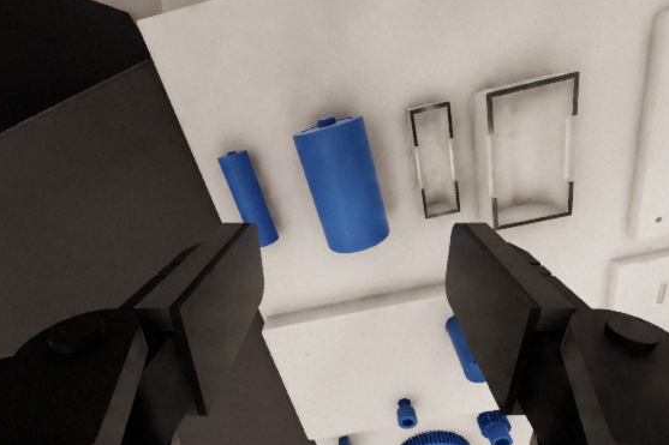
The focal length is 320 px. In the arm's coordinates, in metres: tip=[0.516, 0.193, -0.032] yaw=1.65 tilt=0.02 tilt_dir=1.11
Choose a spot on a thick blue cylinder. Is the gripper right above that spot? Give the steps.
Thick blue cylinder: pixel (323, 149)
Going straight down, the gripper lands at: (352, 189)
Gap right in the image ≈ -0.012 m
Gap up in the image ≈ 0.017 m
Image right, in the arm's axes = (cos(yaw), sin(yaw)) = (cos(1.65), sin(1.65)) = (-0.079, 0.997)
Image up, in the arm's axes = (-sin(yaw), cos(yaw)) = (-0.997, -0.079)
Move = gap right × image right + gap up × image up = -0.012 × (-0.079, 0.997) + 0.017 × (-0.997, -0.079) = (-0.016, -0.013) m
New position = tip + move = (0.516, 0.193) + (-0.016, -0.013) = (0.500, 0.180) m
Length of the move = √((-0.016)² + (-0.013)²) = 0.021 m
Lined up (within 0.02 m)? 0.021 ≥ 0.02, so no
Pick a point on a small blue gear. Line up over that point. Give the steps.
Small blue gear: pixel (501, 440)
Going straight down, the gripper lands at: (352, 189)
Gap right in the image ≈ 0.111 m
Gap up in the image ≈ -0.196 m
Image right, in the arm's axes = (cos(yaw), sin(yaw)) = (cos(1.65), sin(1.65)) = (-0.079, 0.997)
Image up, in the arm's axes = (-sin(yaw), cos(yaw)) = (-0.997, -0.079)
Move = gap right × image right + gap up × image up = 0.111 × (-0.079, 0.997) + (-0.196) × (-0.997, -0.079) = (0.187, 0.126) m
New position = tip + move = (0.516, 0.193) + (0.187, 0.126) = (0.703, 0.319) m
Length of the move = √(0.187² + 0.126²) = 0.225 m
Lined up to begin with (within 0.02 m)? 0.225 ≥ 0.02, so no
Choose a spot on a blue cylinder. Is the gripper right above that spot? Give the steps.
Blue cylinder: pixel (252, 192)
Going straight down, the gripper lands at: (352, 189)
Gap right in the image ≈ -0.050 m
Gap up in the image ≈ -0.007 m
Image right, in the arm's axes = (cos(yaw), sin(yaw)) = (cos(1.65), sin(1.65)) = (-0.079, 0.997)
Image up, in the arm's axes = (-sin(yaw), cos(yaw)) = (-0.997, -0.079)
Move = gap right × image right + gap up × image up = -0.050 × (-0.079, 0.997) + (-0.007) × (-0.997, -0.079) = (0.011, -0.049) m
New position = tip + move = (0.516, 0.193) + (0.011, -0.049) = (0.527, 0.144) m
Length of the move = √(0.011² + (-0.049)²) = 0.050 m
Lined up (within 0.02 m)? 0.050 ≥ 0.02, so no
